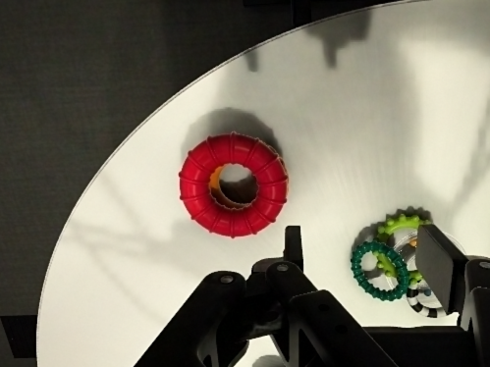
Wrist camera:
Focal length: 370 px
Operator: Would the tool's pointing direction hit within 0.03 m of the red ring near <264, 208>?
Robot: No.
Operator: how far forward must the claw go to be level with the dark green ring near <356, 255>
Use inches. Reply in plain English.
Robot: Moving straight along its axis, the tool tip reaches the level of the dark green ring near <356, 255> after 6.9 in.
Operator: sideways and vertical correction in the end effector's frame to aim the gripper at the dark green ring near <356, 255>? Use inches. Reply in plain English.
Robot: The alignment correction needed for the dark green ring near <356, 255> in the end effector's frame is 1.5 in right and 4.1 in down.
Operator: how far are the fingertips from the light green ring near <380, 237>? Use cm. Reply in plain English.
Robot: The separation between the fingertips and the light green ring near <380, 237> measures 20.5 cm.
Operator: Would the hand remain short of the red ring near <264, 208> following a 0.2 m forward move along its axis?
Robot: No.
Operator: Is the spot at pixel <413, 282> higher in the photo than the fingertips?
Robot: No.
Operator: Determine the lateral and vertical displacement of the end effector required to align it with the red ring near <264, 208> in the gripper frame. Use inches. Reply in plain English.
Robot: To line the gripper up with the red ring near <264, 208> in its own frame, it should move 2.1 in left and 1.5 in down.
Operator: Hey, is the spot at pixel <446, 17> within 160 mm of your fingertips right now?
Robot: No.
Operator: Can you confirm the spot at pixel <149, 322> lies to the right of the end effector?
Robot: No.
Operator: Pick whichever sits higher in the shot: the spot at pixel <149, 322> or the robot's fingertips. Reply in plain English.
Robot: The robot's fingertips are higher in the shot.
